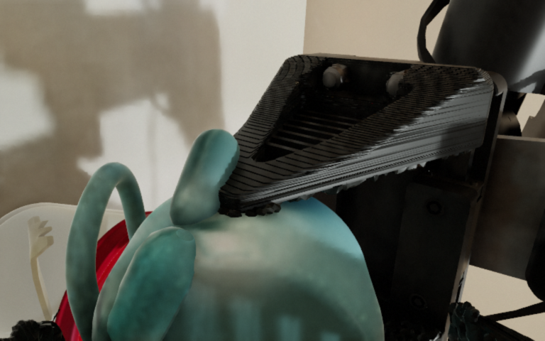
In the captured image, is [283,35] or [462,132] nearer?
[462,132]

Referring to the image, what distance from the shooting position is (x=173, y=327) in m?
0.074

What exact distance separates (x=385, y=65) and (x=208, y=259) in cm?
8.3

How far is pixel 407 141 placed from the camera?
0.094 metres

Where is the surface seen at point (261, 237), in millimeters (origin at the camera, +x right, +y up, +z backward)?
(-2, -12, -73)

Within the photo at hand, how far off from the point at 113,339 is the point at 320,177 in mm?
51

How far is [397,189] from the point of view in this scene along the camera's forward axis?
143 millimetres

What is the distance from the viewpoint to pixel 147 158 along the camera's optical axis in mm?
328

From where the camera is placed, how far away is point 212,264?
70 millimetres

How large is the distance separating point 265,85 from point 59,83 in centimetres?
31.5

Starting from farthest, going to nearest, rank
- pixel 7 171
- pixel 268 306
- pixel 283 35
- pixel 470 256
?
1. pixel 283 35
2. pixel 7 171
3. pixel 470 256
4. pixel 268 306

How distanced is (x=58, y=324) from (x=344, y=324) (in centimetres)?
14.3

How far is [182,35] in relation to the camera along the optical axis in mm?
345

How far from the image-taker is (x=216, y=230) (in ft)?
0.242

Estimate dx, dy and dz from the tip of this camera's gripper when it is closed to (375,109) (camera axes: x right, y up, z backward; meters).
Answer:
(0.034, 0.056, -0.023)

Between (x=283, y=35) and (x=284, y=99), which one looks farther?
(x=283, y=35)

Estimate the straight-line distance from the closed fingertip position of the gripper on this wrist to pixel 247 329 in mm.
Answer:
20

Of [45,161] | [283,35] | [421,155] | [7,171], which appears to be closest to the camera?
[421,155]

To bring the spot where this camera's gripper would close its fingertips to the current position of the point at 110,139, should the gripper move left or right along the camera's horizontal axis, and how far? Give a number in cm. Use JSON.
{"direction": "left", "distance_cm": 11.3}

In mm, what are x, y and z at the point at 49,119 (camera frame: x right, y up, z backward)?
(-134, 30, -238)

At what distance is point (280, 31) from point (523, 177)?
45.7cm

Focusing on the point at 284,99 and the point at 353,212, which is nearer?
the point at 284,99

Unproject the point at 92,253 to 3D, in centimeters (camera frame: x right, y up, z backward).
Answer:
(-4.3, -2.0, -9.4)

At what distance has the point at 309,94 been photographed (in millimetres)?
128

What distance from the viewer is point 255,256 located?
0.232 ft

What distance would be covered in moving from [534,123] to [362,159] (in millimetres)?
188

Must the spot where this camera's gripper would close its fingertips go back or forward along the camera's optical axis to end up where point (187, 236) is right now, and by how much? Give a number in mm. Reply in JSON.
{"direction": "back", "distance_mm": 20}
